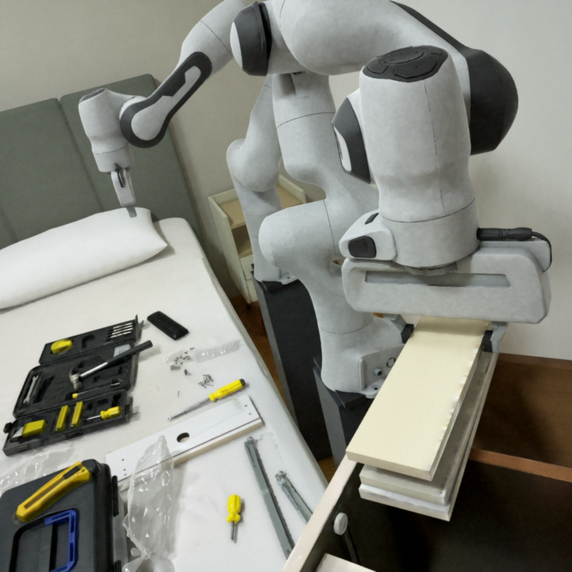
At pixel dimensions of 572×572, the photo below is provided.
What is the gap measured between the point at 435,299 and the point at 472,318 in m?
0.04

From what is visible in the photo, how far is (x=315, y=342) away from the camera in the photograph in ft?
5.40

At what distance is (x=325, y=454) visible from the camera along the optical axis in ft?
6.16

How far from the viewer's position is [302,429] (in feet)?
5.87

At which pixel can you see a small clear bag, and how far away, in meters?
(222,349), 1.443 meters

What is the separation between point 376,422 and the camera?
18.99 inches

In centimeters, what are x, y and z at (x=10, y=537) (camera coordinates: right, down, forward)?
(-46.3, 42.2, 88.1)

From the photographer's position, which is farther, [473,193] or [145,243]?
[145,243]

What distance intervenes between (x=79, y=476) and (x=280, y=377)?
92.4 centimetres

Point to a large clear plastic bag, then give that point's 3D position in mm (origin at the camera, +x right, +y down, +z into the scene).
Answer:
(151, 527), at (-246, 443, 963)

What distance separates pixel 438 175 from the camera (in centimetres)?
43.7

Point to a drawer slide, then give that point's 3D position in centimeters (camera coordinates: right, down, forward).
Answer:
(260, 472), at (-5.2, 37.3, 104.9)

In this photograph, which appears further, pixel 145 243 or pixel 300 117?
pixel 145 243

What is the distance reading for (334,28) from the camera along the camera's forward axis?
0.63 m

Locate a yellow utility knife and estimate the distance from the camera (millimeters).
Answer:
[36, 500], 918 millimeters

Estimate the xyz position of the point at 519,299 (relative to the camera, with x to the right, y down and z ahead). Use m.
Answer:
(0.212, 0.012, 0.477)

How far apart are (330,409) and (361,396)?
4.75 inches

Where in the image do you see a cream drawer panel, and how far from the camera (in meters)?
[429, 387], 0.503 meters

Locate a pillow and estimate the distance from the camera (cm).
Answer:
(39, 263), 195.4 cm

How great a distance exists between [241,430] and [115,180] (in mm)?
647

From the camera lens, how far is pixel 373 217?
1.727 ft

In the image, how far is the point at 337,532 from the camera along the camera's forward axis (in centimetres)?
47.7

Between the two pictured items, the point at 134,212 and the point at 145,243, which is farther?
the point at 145,243
